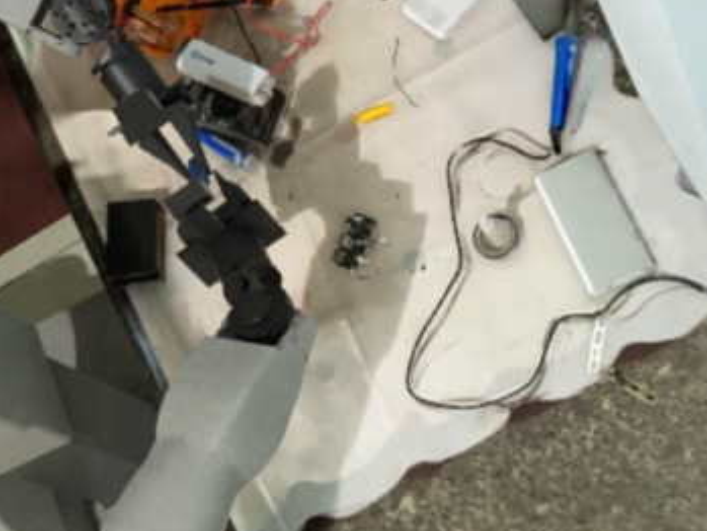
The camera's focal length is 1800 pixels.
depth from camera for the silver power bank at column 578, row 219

The camera is 1.95 m from the silver power bank at column 578, row 219.

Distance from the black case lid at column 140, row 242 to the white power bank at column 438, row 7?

Around 0.43 m.

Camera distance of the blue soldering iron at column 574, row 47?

That's 1.99 m.

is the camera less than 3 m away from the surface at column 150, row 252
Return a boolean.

true

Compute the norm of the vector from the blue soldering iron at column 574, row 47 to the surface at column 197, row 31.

roughly 0.46 m

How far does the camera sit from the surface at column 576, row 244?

Around 1.94 m.

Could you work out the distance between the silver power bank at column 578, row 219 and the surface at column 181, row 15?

Looks like 0.56 m.

